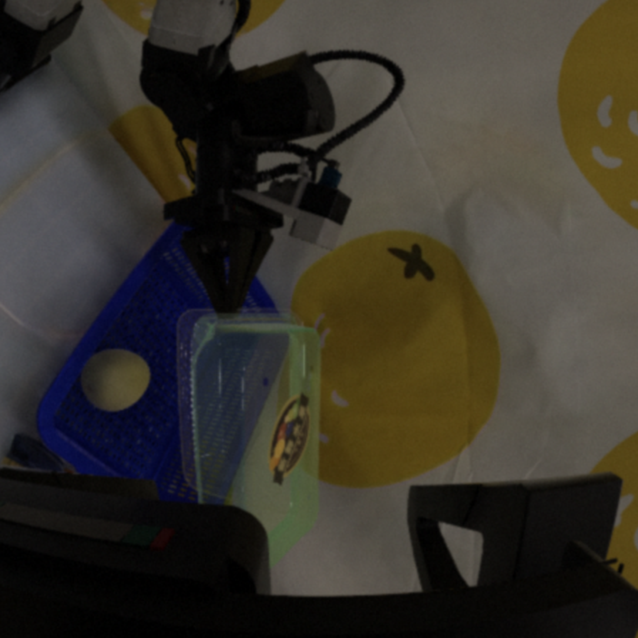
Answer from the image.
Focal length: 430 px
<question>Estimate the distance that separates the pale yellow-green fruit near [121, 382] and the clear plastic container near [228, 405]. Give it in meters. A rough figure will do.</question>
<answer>0.26 m</answer>
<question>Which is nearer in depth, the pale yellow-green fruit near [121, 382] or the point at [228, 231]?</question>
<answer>the point at [228, 231]</answer>
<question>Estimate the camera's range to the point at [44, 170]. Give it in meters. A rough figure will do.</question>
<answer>0.42 m</answer>
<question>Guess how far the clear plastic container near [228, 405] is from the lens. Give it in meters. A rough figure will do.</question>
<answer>0.22 m</answer>
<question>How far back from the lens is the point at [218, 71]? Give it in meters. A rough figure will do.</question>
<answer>0.32 m</answer>
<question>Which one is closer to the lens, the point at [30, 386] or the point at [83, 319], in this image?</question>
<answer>the point at [30, 386]</answer>
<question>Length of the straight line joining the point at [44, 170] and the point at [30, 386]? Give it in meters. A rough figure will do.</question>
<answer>0.26 m</answer>
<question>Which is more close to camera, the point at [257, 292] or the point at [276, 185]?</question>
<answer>the point at [276, 185]</answer>
